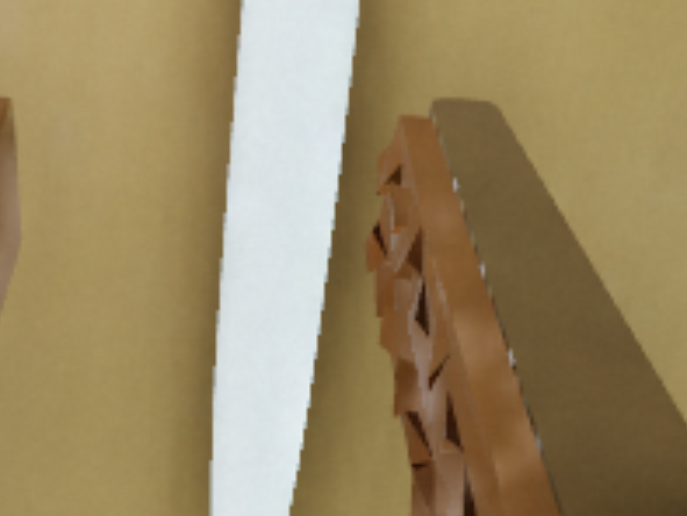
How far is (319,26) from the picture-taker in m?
0.100

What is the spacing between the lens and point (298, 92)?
10.2cm

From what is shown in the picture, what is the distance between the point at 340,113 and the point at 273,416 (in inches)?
1.33

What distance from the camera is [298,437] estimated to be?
0.117 m

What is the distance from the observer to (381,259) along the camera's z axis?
6.8 centimetres

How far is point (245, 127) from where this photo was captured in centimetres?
10.4

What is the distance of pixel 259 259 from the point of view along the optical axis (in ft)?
0.352

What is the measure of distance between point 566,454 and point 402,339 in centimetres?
1.8

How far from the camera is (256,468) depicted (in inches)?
4.54

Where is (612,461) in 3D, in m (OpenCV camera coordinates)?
(0.010, 0.008, 0.044)

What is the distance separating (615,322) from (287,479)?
7.3 centimetres

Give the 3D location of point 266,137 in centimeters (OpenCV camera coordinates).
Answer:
(-0.8, -1.2, 10.3)

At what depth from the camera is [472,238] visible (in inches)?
2.19

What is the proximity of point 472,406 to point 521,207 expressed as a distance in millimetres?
15

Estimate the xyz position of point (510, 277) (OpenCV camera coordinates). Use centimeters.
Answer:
(0.8, 0.1, 5.3)

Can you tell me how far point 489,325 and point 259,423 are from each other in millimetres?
66

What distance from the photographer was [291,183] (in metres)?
0.105

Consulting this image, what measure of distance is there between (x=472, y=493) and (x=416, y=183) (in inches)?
0.81
